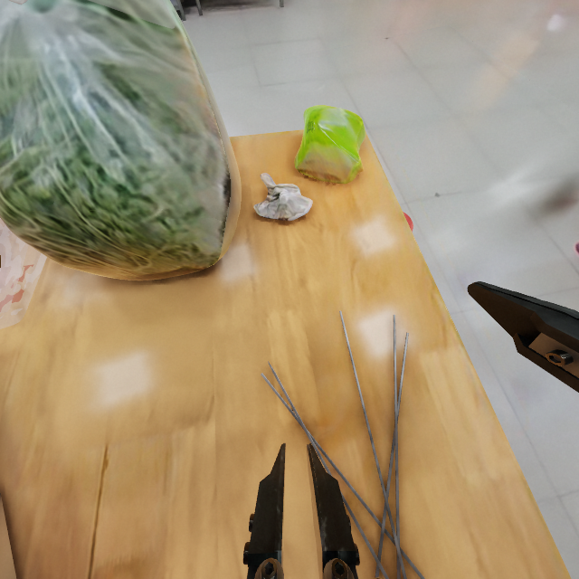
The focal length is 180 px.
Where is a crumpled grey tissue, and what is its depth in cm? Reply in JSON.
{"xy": [289, 199], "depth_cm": 24.7}
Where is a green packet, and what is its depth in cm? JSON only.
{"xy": [346, 134], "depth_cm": 26.7}
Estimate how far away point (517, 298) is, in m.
0.084
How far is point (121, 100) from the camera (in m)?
0.139
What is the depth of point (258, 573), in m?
0.060
